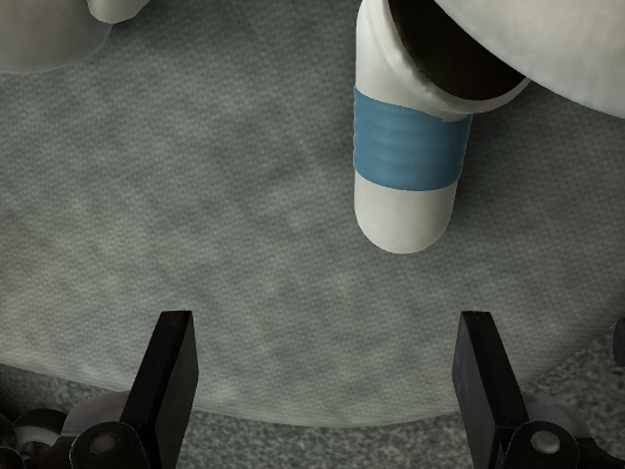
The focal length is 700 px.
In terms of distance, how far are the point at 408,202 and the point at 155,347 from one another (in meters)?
0.095

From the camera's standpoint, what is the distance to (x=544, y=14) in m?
0.135

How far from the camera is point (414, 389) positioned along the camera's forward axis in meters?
0.281

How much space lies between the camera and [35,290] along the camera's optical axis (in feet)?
0.975

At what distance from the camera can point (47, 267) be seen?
29.1 cm

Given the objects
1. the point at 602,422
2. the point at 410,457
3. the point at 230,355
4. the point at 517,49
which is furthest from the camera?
the point at 410,457

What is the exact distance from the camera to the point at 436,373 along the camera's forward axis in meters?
0.276

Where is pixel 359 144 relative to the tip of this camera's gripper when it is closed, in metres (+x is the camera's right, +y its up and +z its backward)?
(0.011, 0.050, -0.040)

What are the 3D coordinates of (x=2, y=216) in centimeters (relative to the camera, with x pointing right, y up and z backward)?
(-12.5, 0.7, -28.4)

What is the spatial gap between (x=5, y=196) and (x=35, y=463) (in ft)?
0.582

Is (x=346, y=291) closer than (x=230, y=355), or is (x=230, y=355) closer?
(x=346, y=291)

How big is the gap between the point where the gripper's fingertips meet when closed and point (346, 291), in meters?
0.094

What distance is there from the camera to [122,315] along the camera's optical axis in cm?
29.4

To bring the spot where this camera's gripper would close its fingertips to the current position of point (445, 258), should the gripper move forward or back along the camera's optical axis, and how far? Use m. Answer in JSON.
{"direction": "forward", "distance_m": 0.081}

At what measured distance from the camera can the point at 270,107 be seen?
0.243 m

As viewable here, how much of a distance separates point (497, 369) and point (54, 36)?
13.8 centimetres

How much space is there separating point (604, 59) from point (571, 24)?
1.0cm

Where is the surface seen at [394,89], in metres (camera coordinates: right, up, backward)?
(0.023, 0.041, -0.197)

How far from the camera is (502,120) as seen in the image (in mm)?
232

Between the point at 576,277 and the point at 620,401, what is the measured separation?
0.686 meters

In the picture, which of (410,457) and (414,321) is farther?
(410,457)

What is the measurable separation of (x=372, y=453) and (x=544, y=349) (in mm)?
730

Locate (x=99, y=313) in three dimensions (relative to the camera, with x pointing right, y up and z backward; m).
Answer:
(-0.090, -0.033, -0.296)

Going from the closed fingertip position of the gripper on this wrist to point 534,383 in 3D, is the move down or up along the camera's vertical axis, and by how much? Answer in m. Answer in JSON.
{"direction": "down", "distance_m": 0.162}

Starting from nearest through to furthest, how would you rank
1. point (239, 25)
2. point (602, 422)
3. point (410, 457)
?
1. point (239, 25)
2. point (602, 422)
3. point (410, 457)

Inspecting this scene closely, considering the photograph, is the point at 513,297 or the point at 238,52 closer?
the point at 238,52

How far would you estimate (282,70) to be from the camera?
0.778 feet
